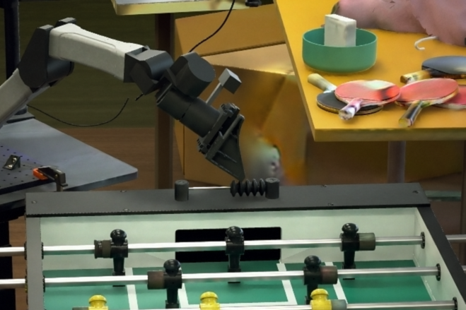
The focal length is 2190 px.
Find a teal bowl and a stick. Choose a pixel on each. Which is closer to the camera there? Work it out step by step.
Teal bowl: pixel (348, 61), depth ~ 501.5 cm
Stick: pixel (233, 240), depth ~ 387.1 cm
Compare the depths: 387.1 < 501.5
Answer: stick
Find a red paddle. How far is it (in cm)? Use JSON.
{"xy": [429, 91], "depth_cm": 482.2}
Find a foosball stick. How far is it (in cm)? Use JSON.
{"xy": [307, 274], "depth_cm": 374.2}
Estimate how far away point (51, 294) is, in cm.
386.7
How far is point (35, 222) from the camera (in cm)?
390.1
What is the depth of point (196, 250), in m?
3.879
